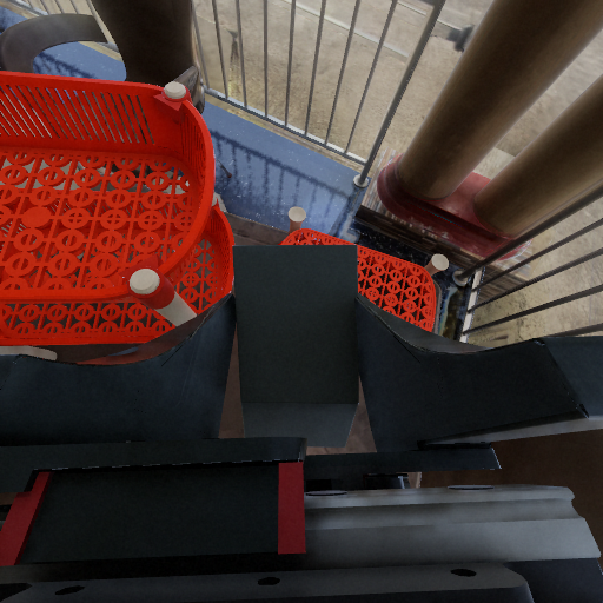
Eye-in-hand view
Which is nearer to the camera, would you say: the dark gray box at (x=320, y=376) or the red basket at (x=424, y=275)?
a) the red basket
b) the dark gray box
b)

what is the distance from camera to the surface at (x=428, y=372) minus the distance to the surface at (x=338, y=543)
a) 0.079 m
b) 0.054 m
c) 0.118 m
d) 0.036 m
d)

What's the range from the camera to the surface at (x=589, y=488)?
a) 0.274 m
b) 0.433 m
b)

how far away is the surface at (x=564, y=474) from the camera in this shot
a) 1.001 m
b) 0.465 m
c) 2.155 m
b)

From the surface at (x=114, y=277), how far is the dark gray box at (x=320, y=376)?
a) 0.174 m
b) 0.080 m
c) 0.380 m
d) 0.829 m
c)

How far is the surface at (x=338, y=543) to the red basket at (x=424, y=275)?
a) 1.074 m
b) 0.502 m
b)

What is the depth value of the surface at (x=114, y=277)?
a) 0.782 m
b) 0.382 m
b)

